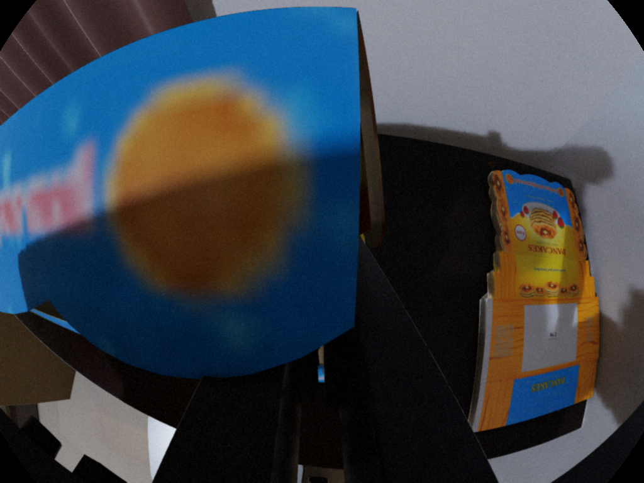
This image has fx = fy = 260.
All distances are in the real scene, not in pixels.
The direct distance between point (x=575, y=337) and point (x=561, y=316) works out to 2 inches.
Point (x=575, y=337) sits 10 inches from the camera.
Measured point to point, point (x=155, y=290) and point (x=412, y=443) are 1 inch apart.
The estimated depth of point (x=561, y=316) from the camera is 11 inches.
